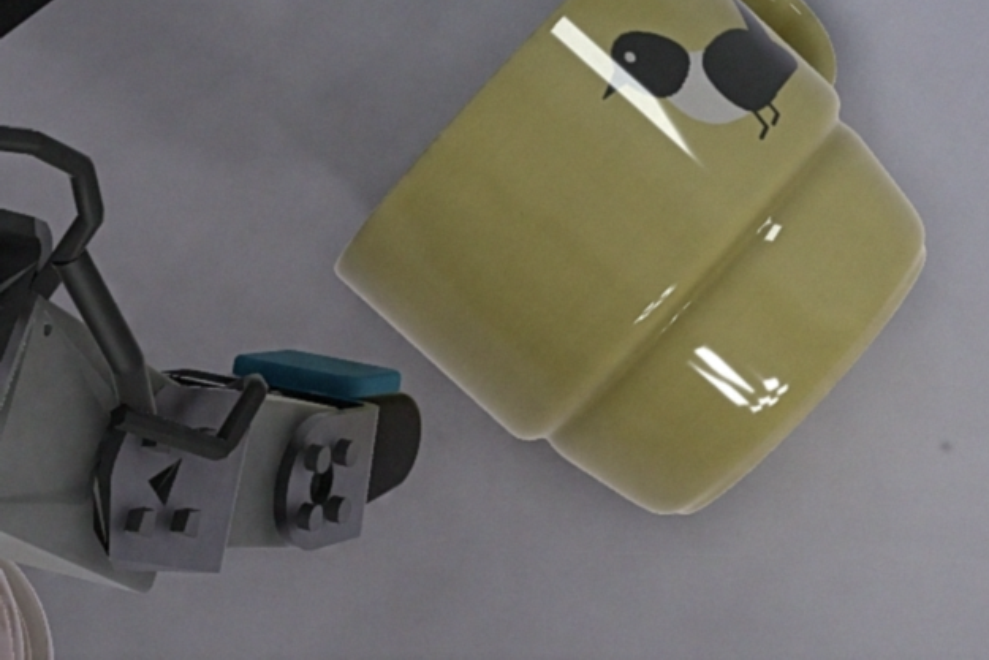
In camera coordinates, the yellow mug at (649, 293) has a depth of 331 mm.
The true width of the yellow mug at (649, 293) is 75 mm.
